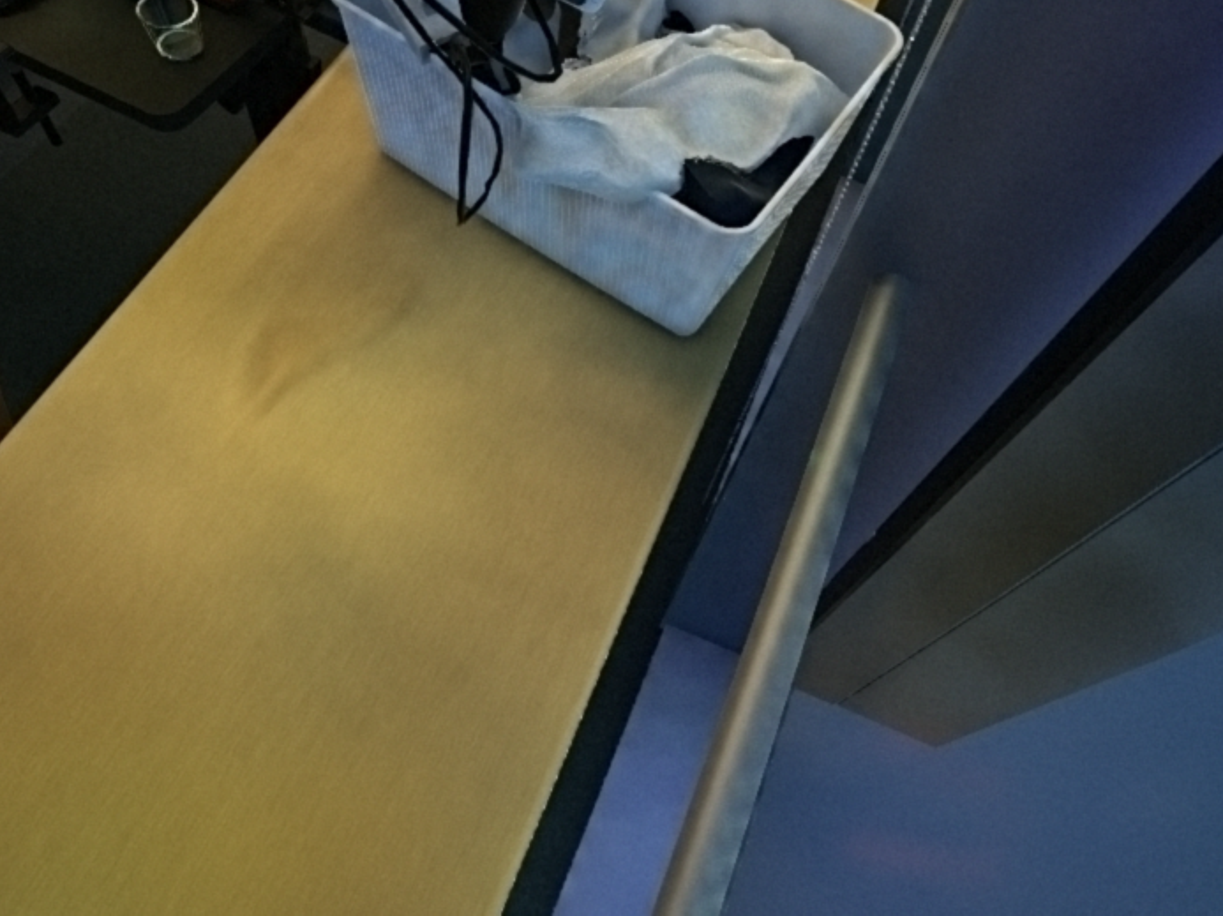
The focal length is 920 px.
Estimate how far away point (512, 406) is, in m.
0.734
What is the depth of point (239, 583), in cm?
63.8
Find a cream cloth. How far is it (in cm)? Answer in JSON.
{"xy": [738, 71], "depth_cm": 69.7}
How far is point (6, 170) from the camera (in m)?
1.663
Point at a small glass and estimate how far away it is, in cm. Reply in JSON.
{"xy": [173, 39], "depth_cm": 80.2}
